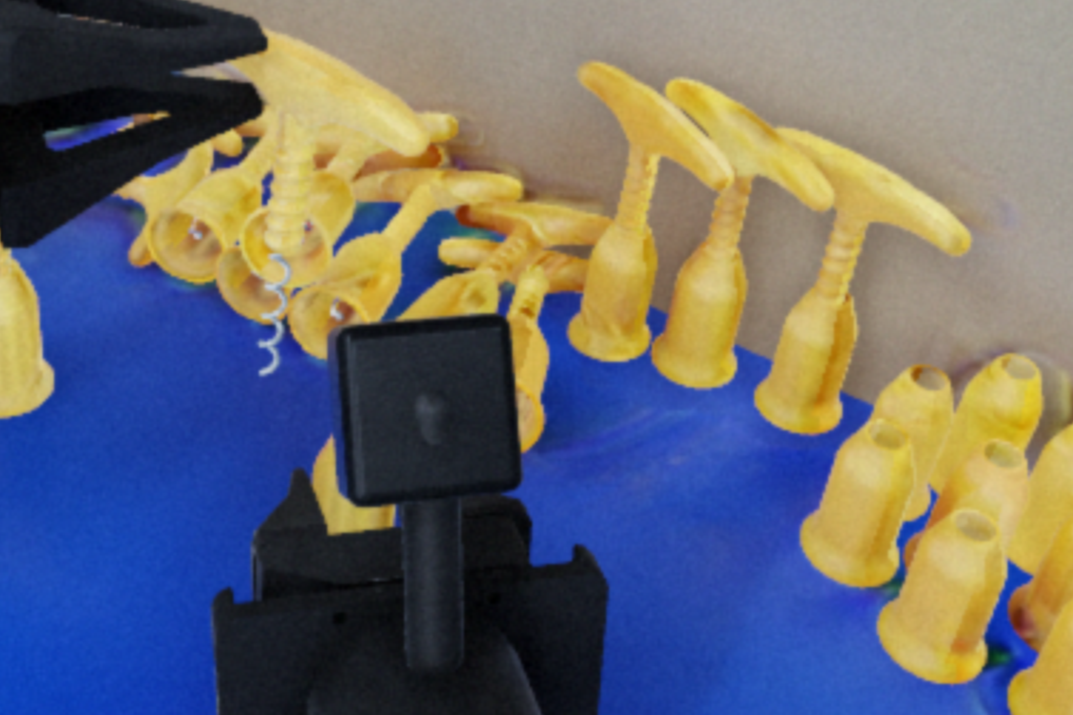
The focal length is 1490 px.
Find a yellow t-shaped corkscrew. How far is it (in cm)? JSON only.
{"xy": [297, 101], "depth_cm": 39.8}
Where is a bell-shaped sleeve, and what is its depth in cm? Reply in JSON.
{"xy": [946, 571], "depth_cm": 45.7}
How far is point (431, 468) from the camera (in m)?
0.34
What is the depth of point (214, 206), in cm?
59.8
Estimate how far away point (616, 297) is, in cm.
57.3
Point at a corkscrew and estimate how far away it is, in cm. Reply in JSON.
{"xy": [619, 92], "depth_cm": 54.4}
